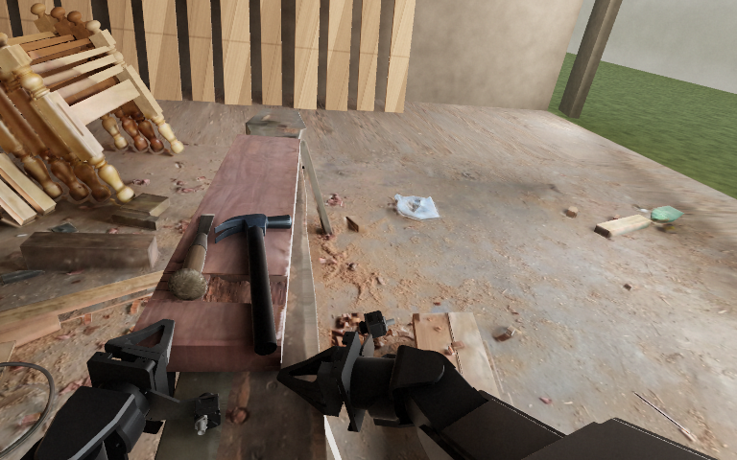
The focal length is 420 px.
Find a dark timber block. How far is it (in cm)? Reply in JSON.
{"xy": [82, 252], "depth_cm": 126.9}
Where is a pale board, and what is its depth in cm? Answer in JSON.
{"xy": [469, 333], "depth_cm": 110.0}
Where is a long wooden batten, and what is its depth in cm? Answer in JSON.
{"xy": [18, 316], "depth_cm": 103.8}
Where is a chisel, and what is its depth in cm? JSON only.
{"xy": [183, 287], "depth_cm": 55.0}
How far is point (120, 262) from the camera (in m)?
1.307
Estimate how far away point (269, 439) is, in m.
0.454
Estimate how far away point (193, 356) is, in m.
0.506
